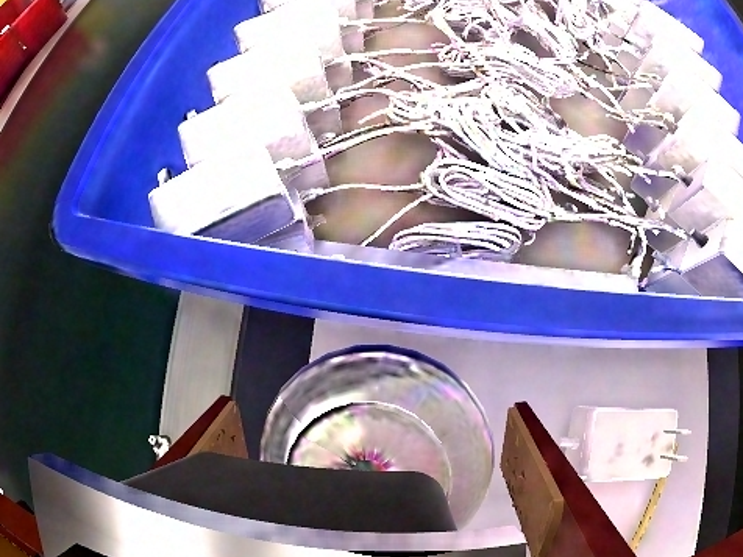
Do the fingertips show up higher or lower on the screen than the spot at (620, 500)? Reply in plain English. The fingertips are higher in the image.
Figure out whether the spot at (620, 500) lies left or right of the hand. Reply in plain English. In the photo, the spot at (620, 500) is found to the right of the gripper.
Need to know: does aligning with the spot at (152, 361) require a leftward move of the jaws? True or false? true
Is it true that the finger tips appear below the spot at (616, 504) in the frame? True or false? False.
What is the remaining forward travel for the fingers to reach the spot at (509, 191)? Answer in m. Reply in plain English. Counting only the direction the gripper points, the spot at (509, 191) is ahead of the jaw tips by 0.097 metres.
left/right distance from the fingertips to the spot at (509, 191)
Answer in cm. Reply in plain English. Taken left-right from the claw, the spot at (509, 191) is located 6.3 centimetres to the right.
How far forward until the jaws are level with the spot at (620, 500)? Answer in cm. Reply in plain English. Ignoring sideways offset, the spot at (620, 500) is ahead of the fingertips along the approach axis by 4.0 centimetres.
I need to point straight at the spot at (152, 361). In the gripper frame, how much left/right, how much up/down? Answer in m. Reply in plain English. Aligning the claw with the spot at (152, 361) in the gripper's frame takes 0.130 metres to the left and 0.022 metres down.
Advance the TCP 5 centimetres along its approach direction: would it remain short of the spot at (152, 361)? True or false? true
